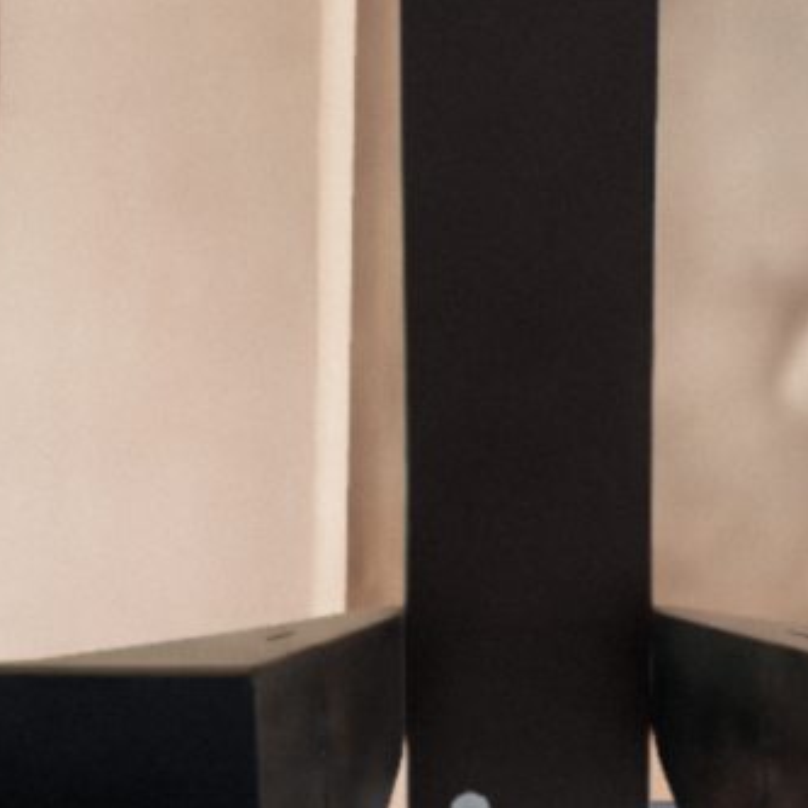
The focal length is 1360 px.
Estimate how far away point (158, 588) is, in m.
0.199
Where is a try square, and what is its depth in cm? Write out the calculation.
Pixel: (537, 408)
Opposite edges: (402, 406), (654, 404)
Size in pixels = √((654 − 402)² + (406 − 404)²) = 252 px
True size ≈ 3.0 cm
Depth = focal length × true size / size in pixels = 1360 × 3.0 / 252 = 16.2 cm
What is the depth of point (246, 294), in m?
0.193
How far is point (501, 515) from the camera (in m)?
0.161
